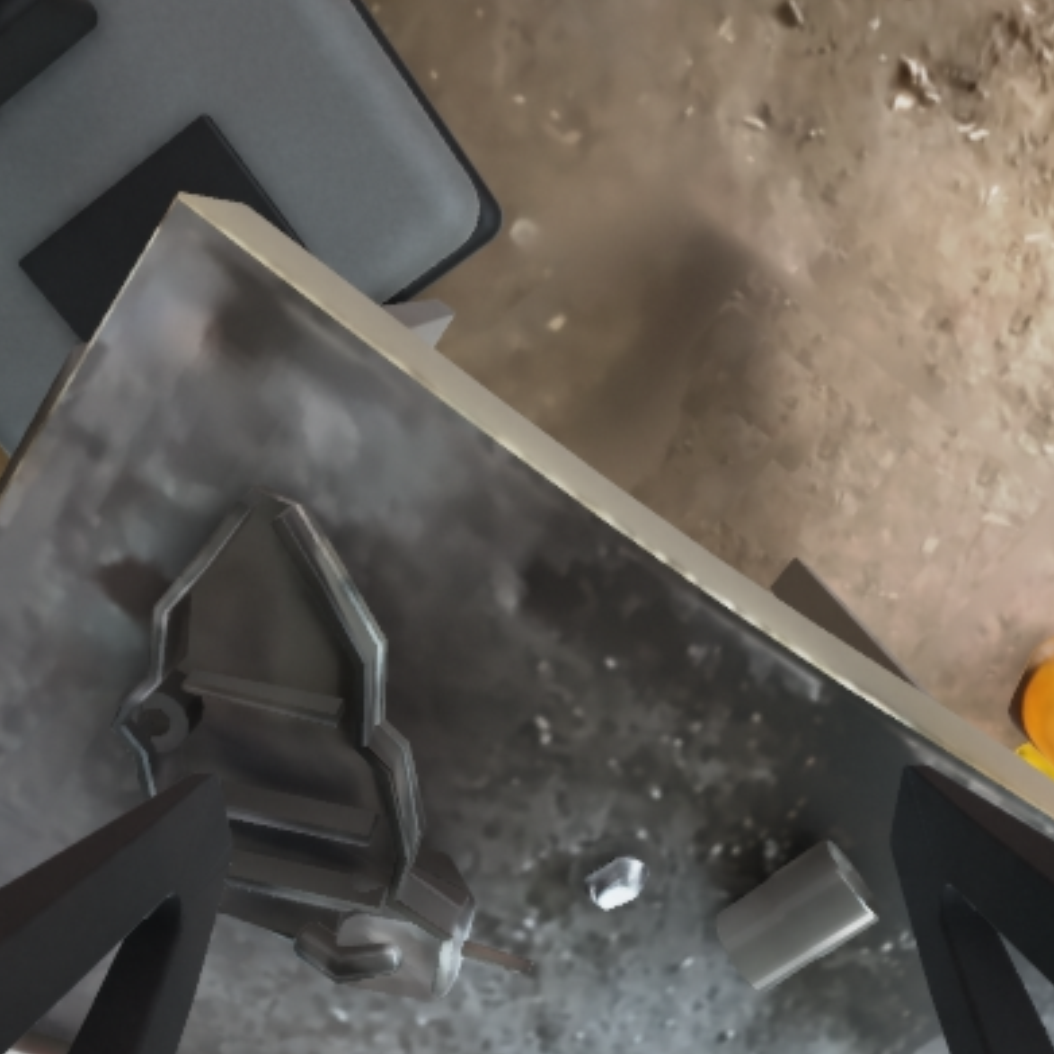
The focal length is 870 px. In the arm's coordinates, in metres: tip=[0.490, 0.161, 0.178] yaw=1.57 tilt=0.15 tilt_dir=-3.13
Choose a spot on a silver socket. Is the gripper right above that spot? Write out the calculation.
Silver socket: at (750, 928)
Where the gripper would land: (565, 547)
Offset right in the picture ≈ 0.048 m
Offset up in the picture ≈ -0.100 m
Picture right, in the arm's axes = (cos(yaw), sin(yaw)) = (cos(1.57), sin(1.57)) = (0.001, 1.000)
Picture up, in the arm's axes = (-sin(yaw), cos(yaw)) = (-1.000, 0.001)
Move = offset right * picture right + offset up * picture up = 0.048 * (0.001, 1.000) + (-0.100) * (-1.000, 0.001) = (0.100, 0.048) m
Goal = tip + move = (0.490, 0.161) + (0.100, 0.048) = (0.590, 0.209) m
Distance to move = sqrt(0.100^2 + 0.048^2) = 0.111 m
Lined up (within 0.02 m)? 0.111 >= 0.02, so no
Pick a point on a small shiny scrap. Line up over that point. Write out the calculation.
Small shiny scrap: at (599, 890)
Where the gripper would land: (565, 547)
Offset right in the picture ≈ 0.008 m
Offset up in the picture ≈ -0.095 m
Picture right, in the arm's axes = (cos(yaw), sin(yaw)) = (cos(1.57), sin(1.57)) = (0.001, 1.000)
Picture up, in the arm's axes = (-sin(yaw), cos(yaw)) = (-1.000, 0.001)
Move = offset right * picture right + offset up * picture up = 0.008 * (0.001, 1.000) + (-0.095) * (-1.000, 0.001) = (0.095, 0.008) m
Goal = tip + move = (0.490, 0.161) + (0.095, 0.008) = (0.585, 0.169) m
Distance to move = sqrt(0.095^2 + 0.008^2) = 0.095 m
Lined up to begin with (within 0.02 m)? 0.095 >= 0.02, so no
